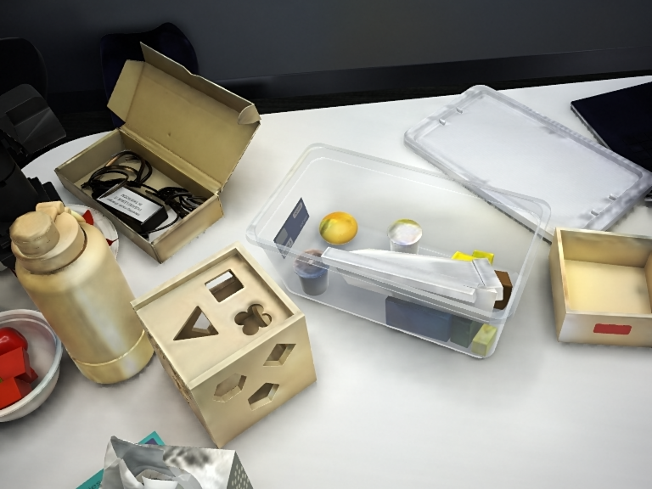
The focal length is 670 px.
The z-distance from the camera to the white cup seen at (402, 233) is 869mm.
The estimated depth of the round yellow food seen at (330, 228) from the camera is 926mm.
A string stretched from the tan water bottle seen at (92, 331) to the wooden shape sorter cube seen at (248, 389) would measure 187mm.
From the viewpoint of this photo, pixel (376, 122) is 1122mm away.
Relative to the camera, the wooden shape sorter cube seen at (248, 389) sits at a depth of 723mm.
